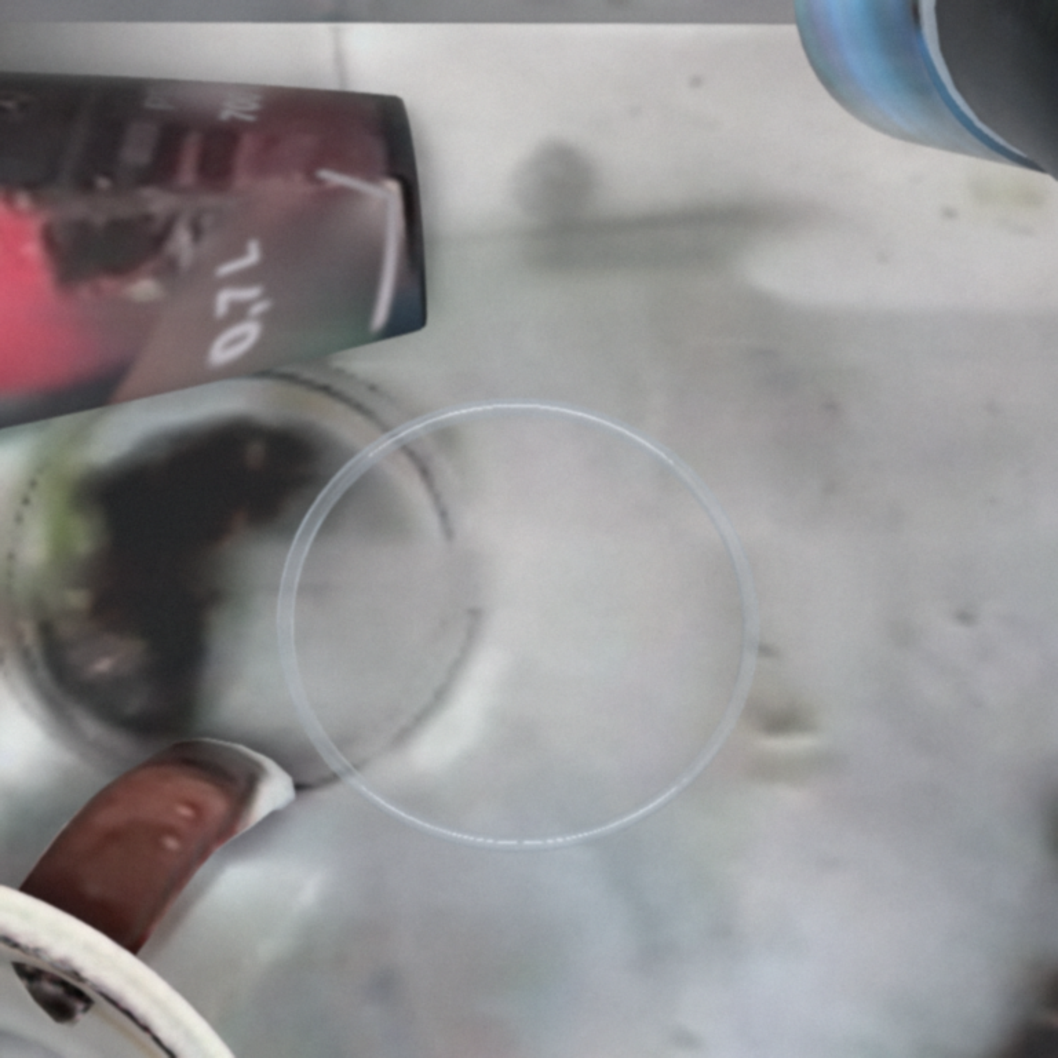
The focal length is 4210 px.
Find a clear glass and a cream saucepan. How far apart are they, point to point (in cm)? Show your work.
Clear glass: pixel (349, 774), depth ≈ 69.1 cm
Cream saucepan: pixel (88, 909), depth ≈ 62.9 cm
Gap across the image ≈ 4.0 cm
Depth gap = 69.1 − 62.9 = 6.2 cm
Straight-line distance = √(gap across the image² + depth gap²) = √(4.0² + 6.2²) = 7.4 cm
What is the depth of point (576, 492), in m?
0.713
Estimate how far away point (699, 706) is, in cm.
70.0
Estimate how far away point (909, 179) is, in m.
0.736
